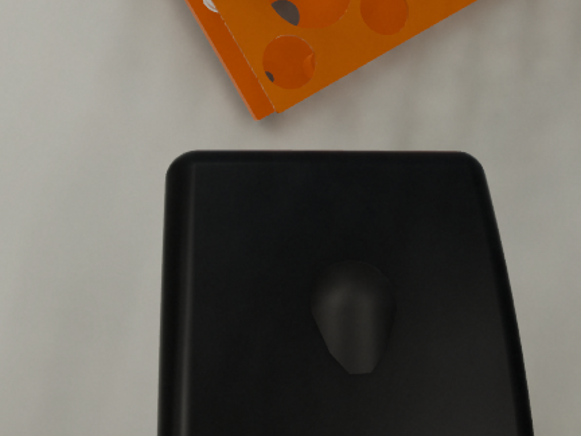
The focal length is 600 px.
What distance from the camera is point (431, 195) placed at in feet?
0.234

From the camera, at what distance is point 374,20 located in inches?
9.35

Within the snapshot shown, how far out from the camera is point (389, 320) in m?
0.063

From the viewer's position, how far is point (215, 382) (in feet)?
0.192

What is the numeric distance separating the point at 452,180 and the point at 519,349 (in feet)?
0.072

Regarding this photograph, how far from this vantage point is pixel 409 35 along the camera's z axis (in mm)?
194

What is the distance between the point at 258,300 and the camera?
0.206 ft

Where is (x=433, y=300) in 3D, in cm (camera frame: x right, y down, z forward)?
(1.6, 0.9, 6.5)

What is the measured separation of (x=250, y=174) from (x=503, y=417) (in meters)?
0.040

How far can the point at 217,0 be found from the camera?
0.592 ft

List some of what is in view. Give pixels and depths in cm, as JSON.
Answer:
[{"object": "orange test tube rack", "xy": [332, 19], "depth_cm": 23.4}]

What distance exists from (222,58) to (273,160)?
6.58 inches

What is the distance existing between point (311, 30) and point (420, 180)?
0.423 ft

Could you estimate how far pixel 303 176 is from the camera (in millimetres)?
70

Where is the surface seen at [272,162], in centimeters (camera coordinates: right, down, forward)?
(-0.2, -0.7, 7.1)
